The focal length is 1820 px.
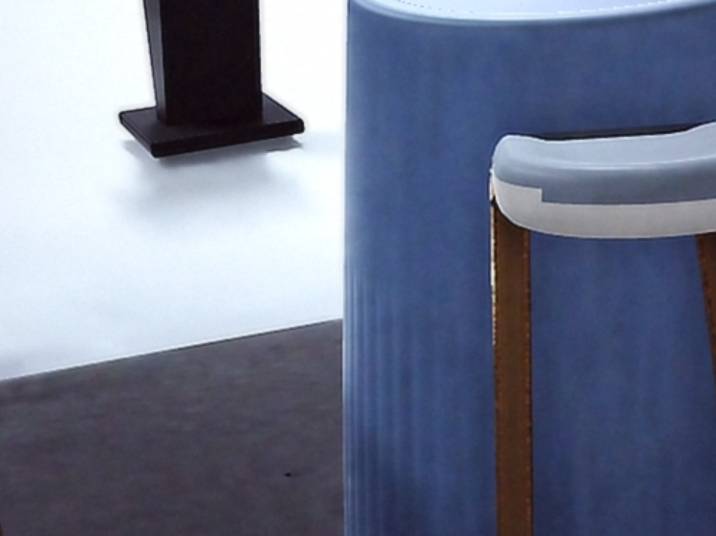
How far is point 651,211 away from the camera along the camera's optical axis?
112 millimetres

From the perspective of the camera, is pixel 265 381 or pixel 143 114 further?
pixel 143 114

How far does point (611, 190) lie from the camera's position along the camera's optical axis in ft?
0.368

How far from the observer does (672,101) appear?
181 mm

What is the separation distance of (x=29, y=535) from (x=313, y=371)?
0.117 meters

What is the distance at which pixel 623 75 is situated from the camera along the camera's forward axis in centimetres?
18.0

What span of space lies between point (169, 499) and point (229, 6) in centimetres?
34.0

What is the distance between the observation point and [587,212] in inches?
4.45

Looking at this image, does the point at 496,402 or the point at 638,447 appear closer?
the point at 496,402

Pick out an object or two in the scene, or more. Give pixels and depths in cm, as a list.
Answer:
- gold wire cup rack (548,192): 11.5 cm

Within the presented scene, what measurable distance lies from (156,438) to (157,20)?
296 millimetres

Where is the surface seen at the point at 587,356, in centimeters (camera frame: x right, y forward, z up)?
(2.4, 18.8, -0.9)

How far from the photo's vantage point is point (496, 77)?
0.602ft

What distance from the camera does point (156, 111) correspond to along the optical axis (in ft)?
2.510

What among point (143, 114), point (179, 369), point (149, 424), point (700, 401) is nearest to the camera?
point (700, 401)

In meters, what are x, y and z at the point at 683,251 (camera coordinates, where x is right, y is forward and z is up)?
(0.033, 0.184, 0.002)

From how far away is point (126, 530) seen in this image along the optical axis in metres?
0.422
